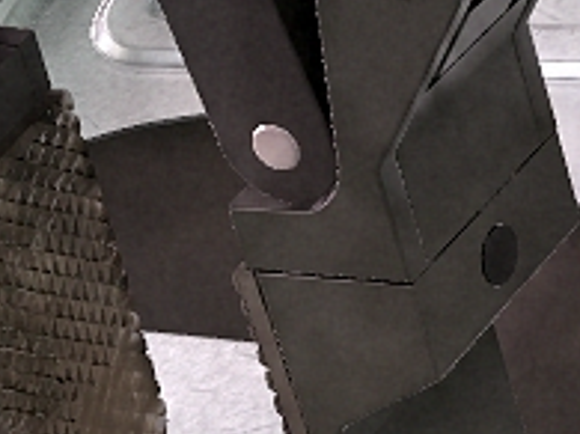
Of the surface at (209,72) and the surface at (182,78), nearest the camera position is the surface at (209,72).
Measured from the camera, the surface at (400,159) is 11 in away.
Of the two, the surface at (313,218) and the surface at (69,373), the farther is the surface at (69,373).
The real-world distance between the surface at (197,212) and the surface at (182,78) is approximately 1 in.
Measured point to point, the surface at (114,25) and the surface at (400,159) are 9 in apart.
Relative to the camera, the surface at (114,25) sits at a depth of 20 in.
From the viewpoint of this photo, the surface at (197,212) is 19 in away.
